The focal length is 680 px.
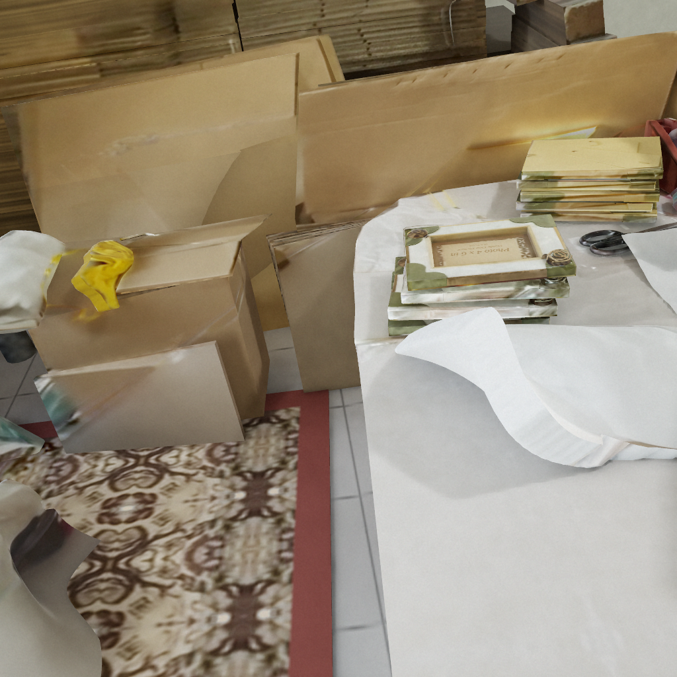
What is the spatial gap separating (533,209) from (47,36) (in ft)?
4.815

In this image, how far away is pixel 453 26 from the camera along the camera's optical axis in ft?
6.015

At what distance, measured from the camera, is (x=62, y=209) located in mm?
1806

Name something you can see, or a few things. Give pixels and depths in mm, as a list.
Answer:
- scissors (606, 242): 1158 mm

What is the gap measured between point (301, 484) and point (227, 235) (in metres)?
0.588

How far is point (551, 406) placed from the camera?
73.7cm

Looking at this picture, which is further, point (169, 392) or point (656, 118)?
point (169, 392)

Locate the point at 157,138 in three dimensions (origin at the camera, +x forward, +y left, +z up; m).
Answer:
(1.765, 0.470, 0.520)

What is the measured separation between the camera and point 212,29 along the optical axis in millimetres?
1896

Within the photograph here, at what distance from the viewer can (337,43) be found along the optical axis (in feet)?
6.184

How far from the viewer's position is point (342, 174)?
145.5cm

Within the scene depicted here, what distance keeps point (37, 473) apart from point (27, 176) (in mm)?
760

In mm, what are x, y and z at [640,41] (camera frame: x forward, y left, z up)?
(1249, -556, 546)

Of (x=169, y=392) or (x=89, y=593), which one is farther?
(x=169, y=392)

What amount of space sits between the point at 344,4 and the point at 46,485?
4.736ft

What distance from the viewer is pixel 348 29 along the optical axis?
186.2cm

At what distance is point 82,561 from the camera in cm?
138.4

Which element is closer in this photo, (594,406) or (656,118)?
(594,406)
